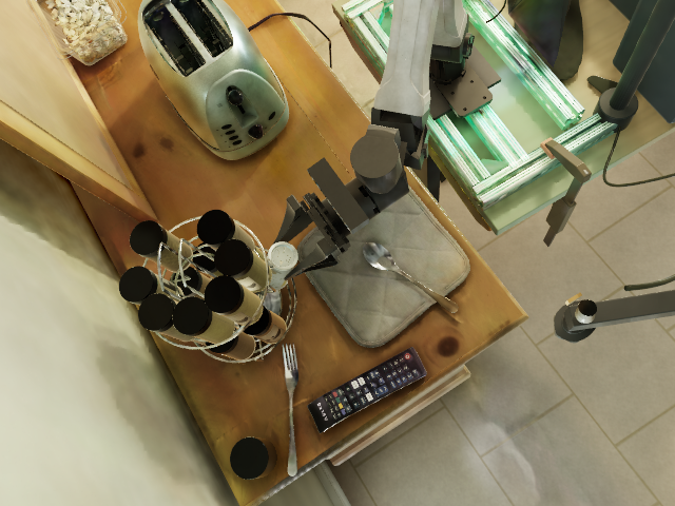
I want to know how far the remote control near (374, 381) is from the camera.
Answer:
About 83.4cm
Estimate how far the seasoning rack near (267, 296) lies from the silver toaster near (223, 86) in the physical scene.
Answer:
About 31.8cm
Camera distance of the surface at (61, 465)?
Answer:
About 54.2cm
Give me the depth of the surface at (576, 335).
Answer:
About 54.9cm
